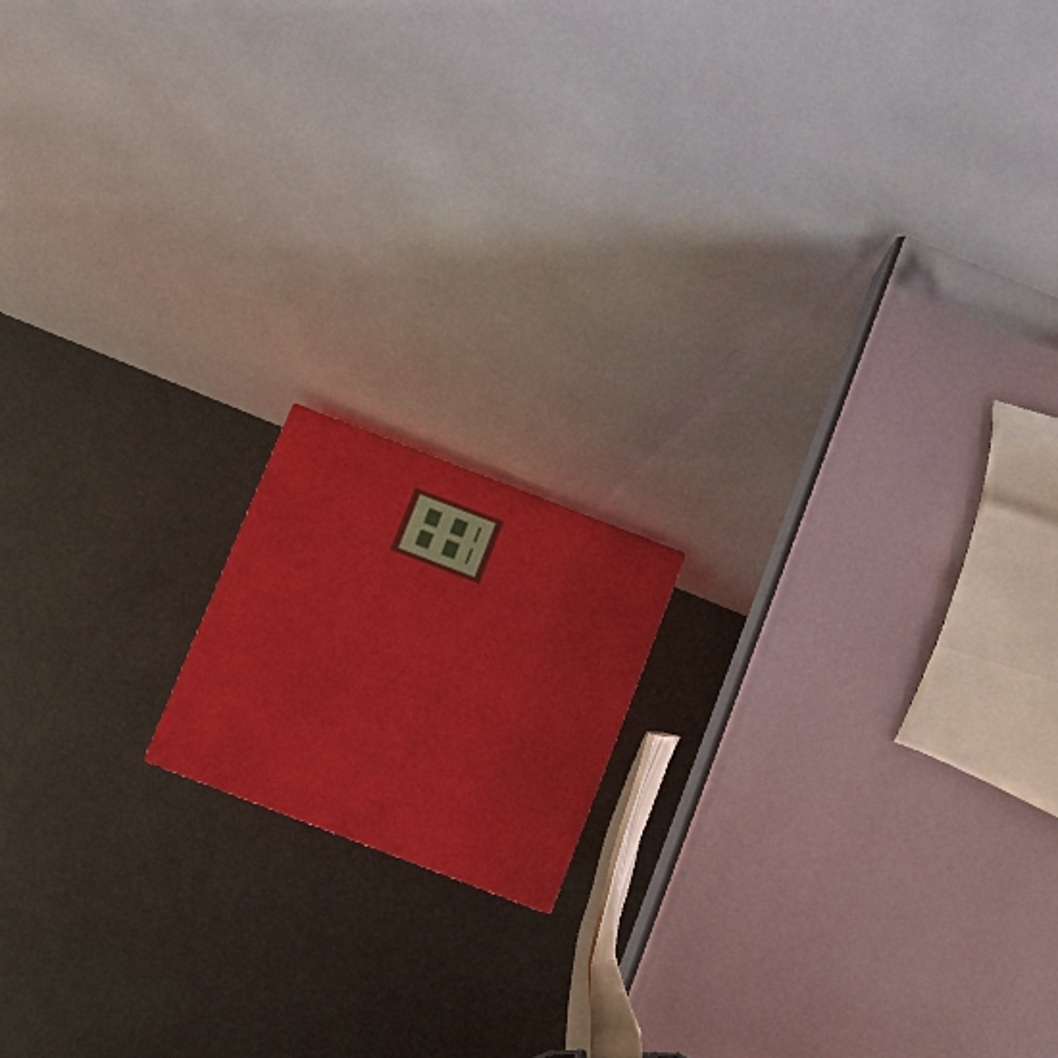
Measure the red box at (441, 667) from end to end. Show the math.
Actual span: about 30.9 cm
Opposite edges: (217, 581), (617, 734)
Span in the image = sqrt((617 - 217)^2 + (734 - 581)^2) = 428 px
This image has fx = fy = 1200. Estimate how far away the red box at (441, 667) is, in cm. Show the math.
Distance = focal length * actual span / span in the image = 1200 * 30.9 / 428 = 86.6 cm
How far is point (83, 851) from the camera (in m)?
1.022
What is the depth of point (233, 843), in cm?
102.9
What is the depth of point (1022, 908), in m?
0.328
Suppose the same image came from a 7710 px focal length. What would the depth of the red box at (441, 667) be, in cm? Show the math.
Distance = focal length * actual span / span in the image = 7710 * 30.9 / 428 = 556.6 cm
